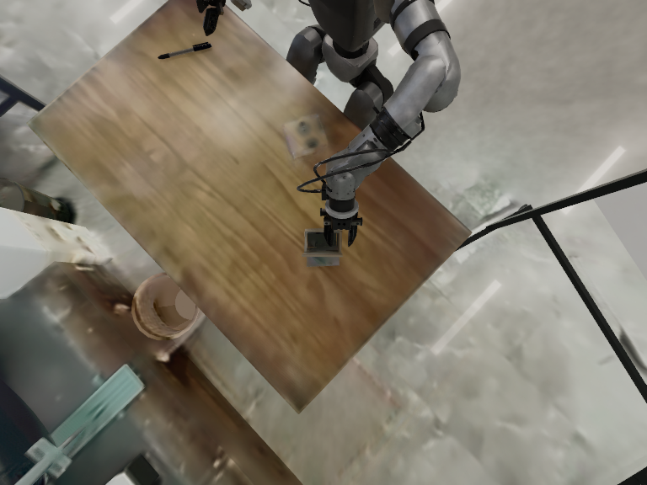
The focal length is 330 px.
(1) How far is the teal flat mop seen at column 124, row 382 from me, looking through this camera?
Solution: ~117.6cm
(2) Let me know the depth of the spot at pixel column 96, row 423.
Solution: ~116.2cm
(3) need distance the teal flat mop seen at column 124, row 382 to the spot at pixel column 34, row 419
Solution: ~30.8cm
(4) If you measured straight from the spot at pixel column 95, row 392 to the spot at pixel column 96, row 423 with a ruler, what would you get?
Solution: ~10.6cm
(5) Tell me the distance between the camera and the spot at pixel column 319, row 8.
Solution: ~68.1cm
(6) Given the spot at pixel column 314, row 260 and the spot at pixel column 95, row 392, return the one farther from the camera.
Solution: The spot at pixel column 95, row 392
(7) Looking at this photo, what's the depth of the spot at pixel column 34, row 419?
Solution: ~113.3cm
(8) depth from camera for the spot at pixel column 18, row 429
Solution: ~107.3cm
